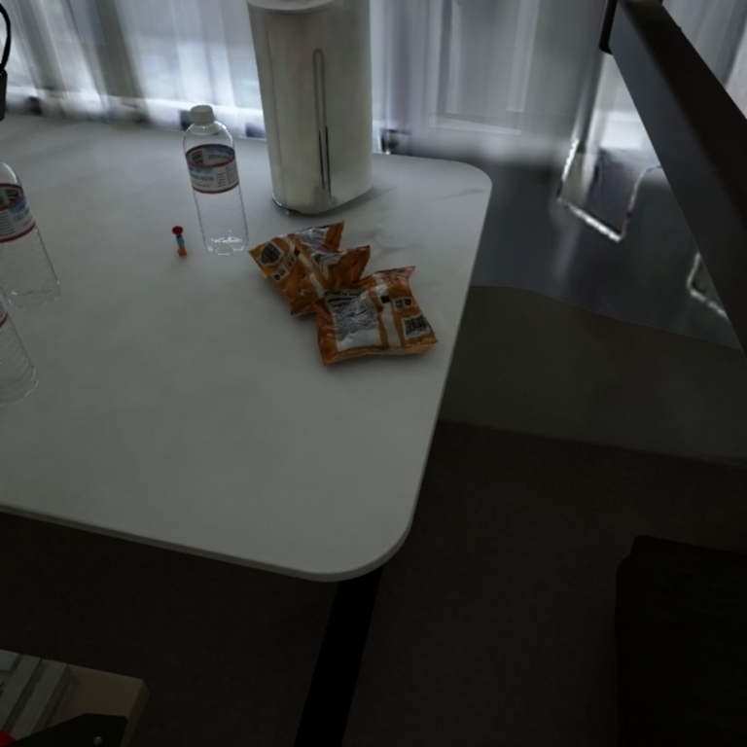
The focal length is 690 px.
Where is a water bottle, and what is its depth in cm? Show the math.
Location: (214, 167)
Endpoints: (205, 125), (226, 255)
Apparent span = sqrt((226 - 205)**2 + (255 - 125)**2) = 132 px
Actual span ~ 17.5 cm
Depth = focal length * actual span / apparent span = 690 * 17.5 / 132 = 91.5 cm
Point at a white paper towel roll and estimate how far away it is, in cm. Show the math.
Location: (332, 58)
Endpoints: (261, 107), (372, 104)
Apparent span = sqrt((372 - 261)**2 + (107 - 104)**2) = 111 px
Actual span ~ 15.4 cm
Depth = focal length * actual span / apparent span = 690 * 15.4 / 111 = 95.7 cm
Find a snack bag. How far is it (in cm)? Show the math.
Location: (371, 309)
Endpoints: (316, 323), (419, 309)
Apparent span = sqrt((419 - 316)**2 + (323 - 309)**2) = 104 px
Actual span ~ 12.4 cm
Depth = focal length * actual span / apparent span = 690 * 12.4 / 104 = 82.3 cm
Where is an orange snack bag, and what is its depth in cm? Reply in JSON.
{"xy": [292, 263], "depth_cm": 88.0}
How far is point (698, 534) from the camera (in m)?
1.49
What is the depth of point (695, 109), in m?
0.22
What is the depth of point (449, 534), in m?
1.50
